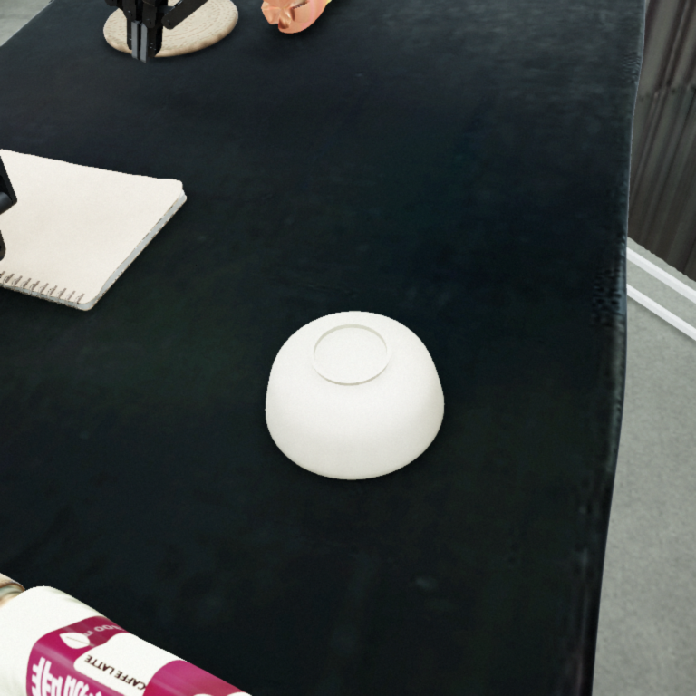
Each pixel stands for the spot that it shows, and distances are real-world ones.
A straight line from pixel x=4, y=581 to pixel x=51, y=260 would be 291 millimetres long.
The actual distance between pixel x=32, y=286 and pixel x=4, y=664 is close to 310 millimetres.
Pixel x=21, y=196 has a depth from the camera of 651 millimetres.
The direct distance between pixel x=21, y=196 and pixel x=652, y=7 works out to 1032 millimetres.
